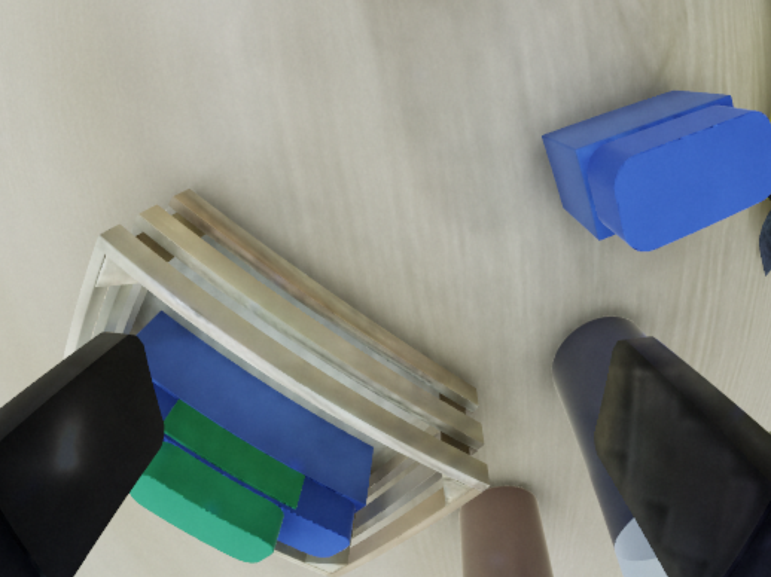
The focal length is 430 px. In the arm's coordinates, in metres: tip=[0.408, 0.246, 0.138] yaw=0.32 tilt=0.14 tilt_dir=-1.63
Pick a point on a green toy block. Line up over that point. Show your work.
Green toy block: at (243, 519)
Spot straight below the gripper: (399, 207)
Offset right in the picture ≈ -0.054 m
Offset up in the picture ≈ -0.096 m
Picture right, in the arm's axes = (cos(yaw), sin(yaw)) = (cos(0.32), sin(0.32)) = (0.949, 0.315)
Picture up, in the arm's axes = (-sin(yaw), cos(yaw)) = (-0.315, 0.949)
Move = offset right × picture right + offset up × picture up = -0.054 × (0.949, 0.315) + (-0.096) × (-0.315, 0.949) = (-0.021, -0.108) m
New position = tip + move = (0.408, 0.246) + (-0.021, -0.108) = (0.387, 0.138) m
Length of the move = √((-0.021)² + (-0.108)²) = 0.110 m
Lined up to begin with (within 0.02 m)? 0.110 ≥ 0.02, so no
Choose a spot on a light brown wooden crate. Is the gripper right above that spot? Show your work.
Light brown wooden crate: at (334, 351)
Spot straight below the gripper: (399, 207)
Offset right in the picture ≈ -0.021 m
Offset up in the picture ≈ -0.041 m
Picture right, in the arm's axes = (cos(yaw), sin(yaw)) = (cos(0.32), sin(0.32)) = (0.949, 0.315)
Picture up, in the arm's axes = (-sin(yaw), cos(yaw)) = (-0.315, 0.949)
Move = offset right × picture right + offset up × picture up = -0.021 × (0.949, 0.315) + (-0.041) × (-0.315, 0.949) = (-0.007, -0.046) m
New position = tip + move = (0.408, 0.246) + (-0.007, -0.046) = (0.401, 0.200) m
Length of the move = √((-0.007)² + (-0.046)²) = 0.047 m
Lined up (within 0.02 m)? 0.047 ≥ 0.02, so no
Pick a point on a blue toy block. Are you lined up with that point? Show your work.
Blue toy block: at (694, 142)
Spot straight below the gripper: (399, 207)
Offset right in the picture ≈ 0.081 m
Offset up in the picture ≈ 0.038 m
Picture right, in the arm's axes = (cos(yaw), sin(yaw)) = (cos(0.32), sin(0.32)) = (0.949, 0.315)
Picture up, in the arm's axes = (-sin(yaw), cos(yaw)) = (-0.315, 0.949)
Move = offset right × picture right + offset up × picture up = 0.081 × (0.949, 0.315) + 0.038 × (-0.315, 0.949) = (0.065, 0.062) m
New position = tip + move = (0.408, 0.246) + (0.065, 0.062) = (0.473, 0.308) m
Length of the move = √(0.065² + 0.062²) = 0.090 m
Lined up (within 0.02 m)? 0.090 ≥ 0.02, so no
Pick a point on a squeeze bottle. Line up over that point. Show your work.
Squeeze bottle: at (508, 528)
Spot straight below the gripper: (399, 207)
Offset right in the picture ≈ 0.059 m
Offset up in the picture ≈ -0.159 m
Picture right, in the arm's axes = (cos(yaw), sin(yaw)) = (cos(0.32), sin(0.32)) = (0.949, 0.315)
Picture up, in the arm's axes = (-sin(yaw), cos(yaw)) = (-0.315, 0.949)
Move = offset right × picture right + offset up × picture up = 0.059 × (0.949, 0.315) + (-0.159) × (-0.315, 0.949) = (0.106, -0.132) m
New position = tip + move = (0.408, 0.246) + (0.106, -0.132) = (0.514, 0.114) m
Length of the move = √(0.106² + (-0.132)²) = 0.169 m
Lined up to begin with (within 0.02 m)? 0.169 ≥ 0.02, so no
